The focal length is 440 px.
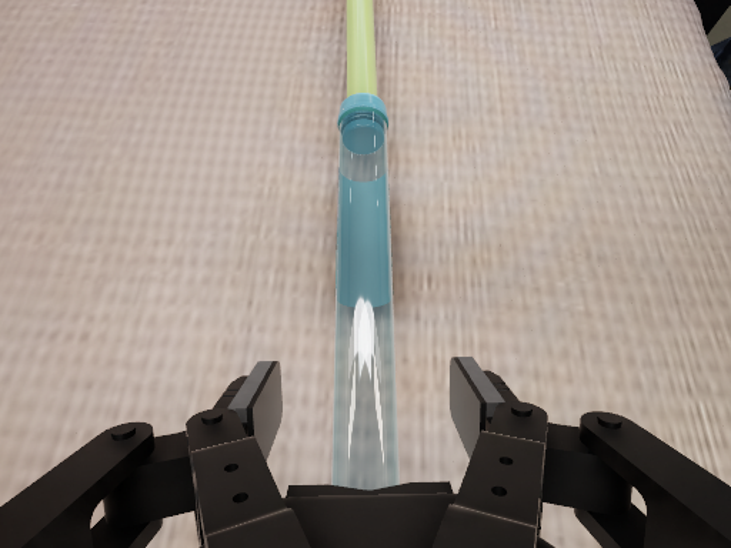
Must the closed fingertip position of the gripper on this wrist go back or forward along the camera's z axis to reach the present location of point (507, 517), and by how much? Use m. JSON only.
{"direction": "back", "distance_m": 0.085}

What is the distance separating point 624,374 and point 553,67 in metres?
0.212

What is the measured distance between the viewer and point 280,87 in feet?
0.978

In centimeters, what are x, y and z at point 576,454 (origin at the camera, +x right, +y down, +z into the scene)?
(4.7, 4.0, 9.9)

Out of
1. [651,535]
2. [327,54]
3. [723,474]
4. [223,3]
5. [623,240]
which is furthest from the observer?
[223,3]

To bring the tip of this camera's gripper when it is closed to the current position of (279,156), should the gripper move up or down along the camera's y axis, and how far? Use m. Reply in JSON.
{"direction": "up", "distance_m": 0.111}

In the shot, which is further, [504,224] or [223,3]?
[223,3]

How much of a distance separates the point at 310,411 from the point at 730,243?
0.246 m

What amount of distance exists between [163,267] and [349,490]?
0.637 feet

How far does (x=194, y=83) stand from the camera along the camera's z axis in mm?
300

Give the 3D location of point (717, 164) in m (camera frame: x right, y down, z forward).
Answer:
(0.215, -0.067, 0.271)

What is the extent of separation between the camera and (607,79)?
0.302 m

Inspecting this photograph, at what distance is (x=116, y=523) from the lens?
9.8cm

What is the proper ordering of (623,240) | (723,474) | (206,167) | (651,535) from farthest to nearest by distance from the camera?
(206,167), (623,240), (723,474), (651,535)

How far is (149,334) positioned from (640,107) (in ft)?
1.076

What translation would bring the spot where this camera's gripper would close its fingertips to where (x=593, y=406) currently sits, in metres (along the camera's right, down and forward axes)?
(0.107, 0.023, 0.058)

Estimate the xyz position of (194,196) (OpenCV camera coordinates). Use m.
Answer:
(-0.100, -0.046, 0.260)

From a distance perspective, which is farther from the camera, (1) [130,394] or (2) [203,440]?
(1) [130,394]

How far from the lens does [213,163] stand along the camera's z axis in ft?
0.887

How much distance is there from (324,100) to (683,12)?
0.281 m

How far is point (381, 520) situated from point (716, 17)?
0.732 meters

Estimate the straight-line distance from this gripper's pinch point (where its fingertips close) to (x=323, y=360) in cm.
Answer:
7.0

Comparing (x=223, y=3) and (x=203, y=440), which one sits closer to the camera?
(x=203, y=440)

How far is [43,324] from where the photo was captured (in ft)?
0.741

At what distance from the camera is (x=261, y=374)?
0.136 metres

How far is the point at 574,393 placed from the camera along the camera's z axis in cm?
21.1

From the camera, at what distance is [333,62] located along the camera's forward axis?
12.16 inches
